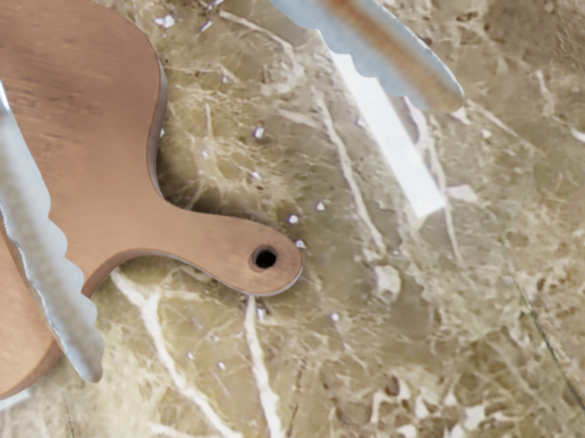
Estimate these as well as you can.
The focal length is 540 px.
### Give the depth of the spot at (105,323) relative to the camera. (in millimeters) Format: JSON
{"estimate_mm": 246}

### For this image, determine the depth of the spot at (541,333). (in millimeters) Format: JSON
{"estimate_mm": 245}

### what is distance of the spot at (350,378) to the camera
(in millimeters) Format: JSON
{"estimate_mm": 241}

